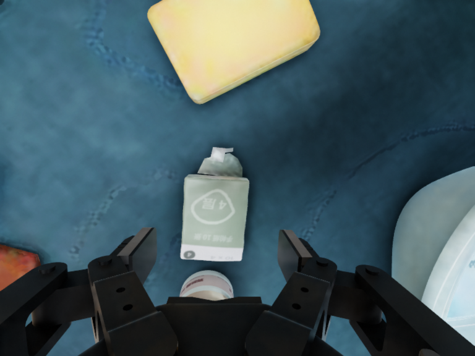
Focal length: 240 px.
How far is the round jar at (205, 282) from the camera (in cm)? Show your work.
True size ≈ 4.5 cm
Opposite edges: (184, 282), (231, 284)
Size in pixels = √((231 − 184)² + (284 − 282)²) = 47 px
Depth = focal length × true size / size in pixels = 240 × 4.5 / 47 = 23.0 cm
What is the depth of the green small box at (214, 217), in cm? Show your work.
True size ≈ 10.1 cm
Opposite edges: (212, 260), (218, 147)
Size in pixels = √((218 − 212)² + (260 − 147)²) = 113 px
Depth = focal length × true size / size in pixels = 240 × 10.1 / 113 = 21.5 cm
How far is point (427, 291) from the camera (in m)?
0.147
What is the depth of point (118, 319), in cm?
6.0
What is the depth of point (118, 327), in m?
0.055
